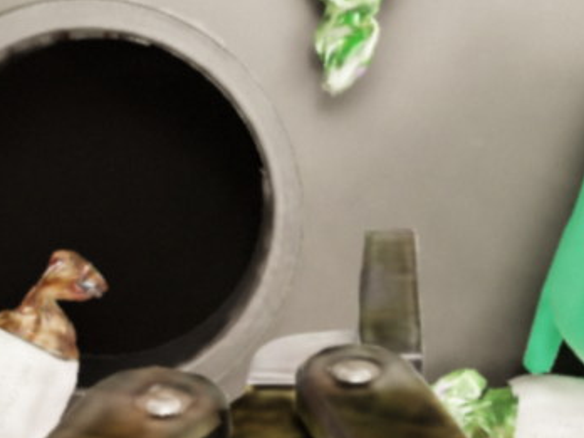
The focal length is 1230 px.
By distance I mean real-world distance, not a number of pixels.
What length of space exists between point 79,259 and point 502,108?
9.2 centimetres

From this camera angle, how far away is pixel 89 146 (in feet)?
0.922

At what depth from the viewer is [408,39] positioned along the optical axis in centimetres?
25.3

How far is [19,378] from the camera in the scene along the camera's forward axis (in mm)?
238

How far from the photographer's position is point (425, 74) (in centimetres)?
25.3

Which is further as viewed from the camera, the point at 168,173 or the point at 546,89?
the point at 168,173

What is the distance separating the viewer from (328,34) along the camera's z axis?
0.797 ft

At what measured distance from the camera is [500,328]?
25.7 cm

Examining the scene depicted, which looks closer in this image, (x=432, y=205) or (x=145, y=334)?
(x=432, y=205)

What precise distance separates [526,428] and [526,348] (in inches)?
0.77

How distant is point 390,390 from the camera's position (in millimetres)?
118

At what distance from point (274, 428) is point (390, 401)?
0.014 m

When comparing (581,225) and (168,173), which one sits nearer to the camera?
(581,225)

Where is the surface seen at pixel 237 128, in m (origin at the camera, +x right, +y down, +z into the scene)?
(-0.012, -0.021, 0.283)

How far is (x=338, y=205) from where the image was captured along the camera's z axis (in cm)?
25.3

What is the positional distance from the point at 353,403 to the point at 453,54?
0.150m

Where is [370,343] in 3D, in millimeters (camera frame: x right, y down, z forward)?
(8, 13, 132)
